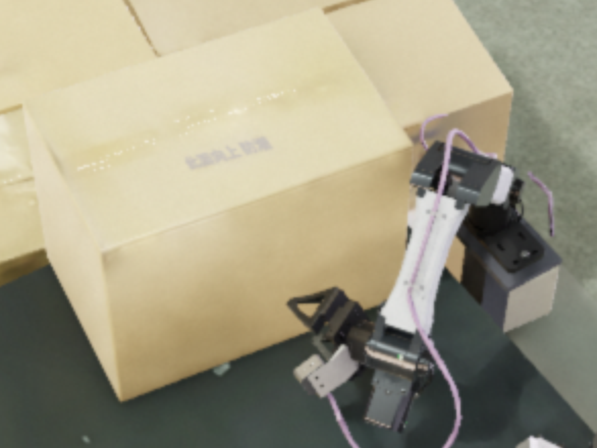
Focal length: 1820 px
Please report the distance between the lens and the closed carton near (259, 141). Answer in a sentence.

From the lens, the closed carton near (259, 141) is about 2.4 m away.

I want to know how far the spot at (269, 422) is from the camera. Answer in a sentence.

The distance between the lens and the spot at (269, 422) is 2.5 m.

Tell me the distance from the viewpoint to the spot at (190, 392). Answer in a sentence.

The camera is separated from the spot at (190, 392) by 2.6 m.

Taking 1 m as the threshold, is the spot at (451, 214) beyond it from the camera?

yes

Depth reading at the spot at (559, 145)? Answer in a sentence.

The z-distance from the camera to the spot at (559, 145) is 3.9 m.

